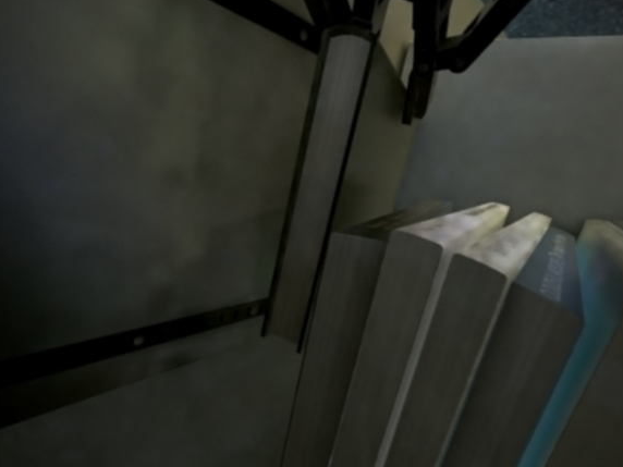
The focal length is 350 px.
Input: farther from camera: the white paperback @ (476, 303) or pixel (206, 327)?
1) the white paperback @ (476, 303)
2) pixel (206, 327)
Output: 2) pixel (206, 327)
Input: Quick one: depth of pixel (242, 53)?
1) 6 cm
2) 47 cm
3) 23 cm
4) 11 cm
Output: 3) 23 cm
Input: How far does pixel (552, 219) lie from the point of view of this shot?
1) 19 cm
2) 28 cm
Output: 2) 28 cm
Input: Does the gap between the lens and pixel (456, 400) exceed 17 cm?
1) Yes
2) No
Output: 2) No
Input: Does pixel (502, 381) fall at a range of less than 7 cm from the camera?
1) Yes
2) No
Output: 2) No
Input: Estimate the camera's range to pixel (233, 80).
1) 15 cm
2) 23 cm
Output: 2) 23 cm
